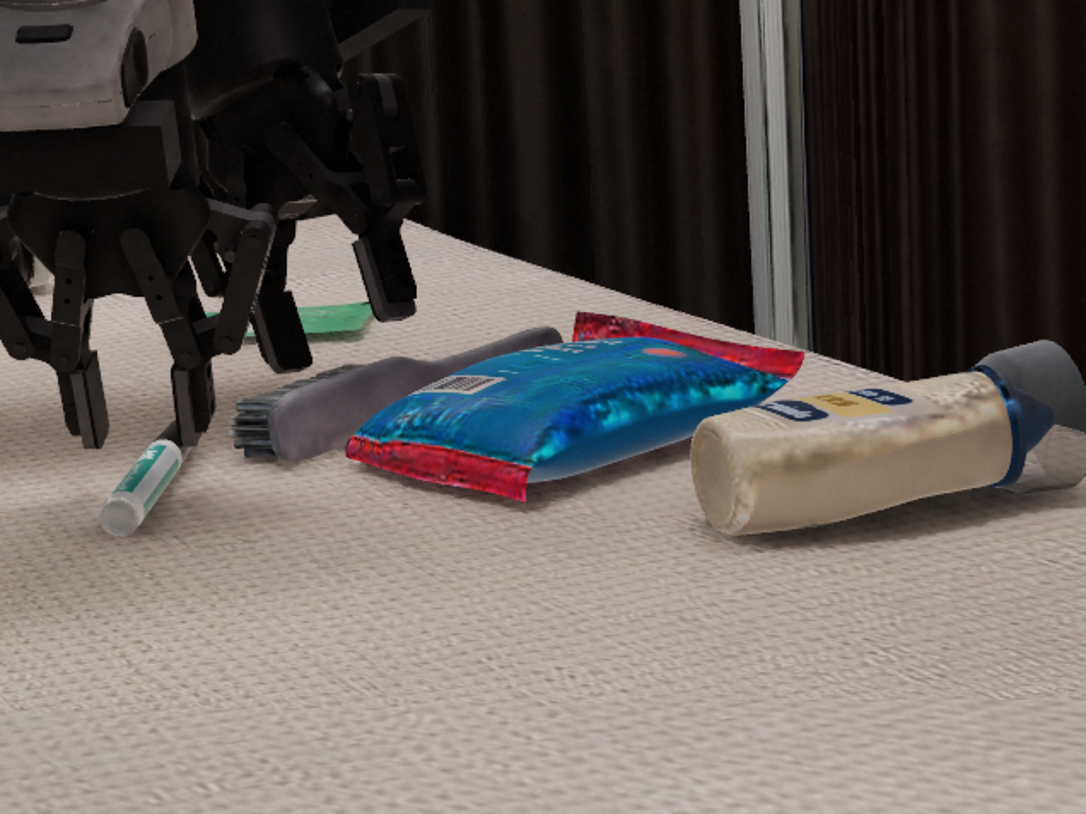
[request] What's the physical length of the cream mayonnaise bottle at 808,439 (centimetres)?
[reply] 12
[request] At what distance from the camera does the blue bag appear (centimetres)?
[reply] 131
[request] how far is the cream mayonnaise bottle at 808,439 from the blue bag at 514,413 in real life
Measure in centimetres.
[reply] 15
